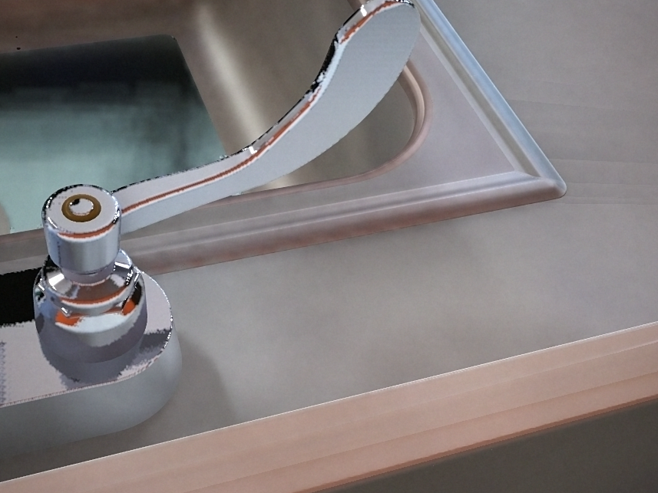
Operator: What's the z-distance of pixel (409, 185) from the camera in m?
Robot: Approximately 0.385m
Operator: Work out whether pixel (636, 373) or pixel (371, 24) is the more distant one.
Robot: Pixel (371, 24)
Operator: how far away is the faucet handle at pixel (355, 74) from the camera in this shot
Answer in m.
Robot: Approximately 0.287m
Operator: Which is more close to camera, pixel (319, 298) or pixel (505, 172)?
Robot: Pixel (319, 298)
Operator: Estimate the distance from the camera to pixel (647, 318). Answer in m.
Robot: Approximately 0.356m
Operator: how far pixel (371, 24) from pixel (653, 134)
Answer in m.
Robot: Approximately 0.197m
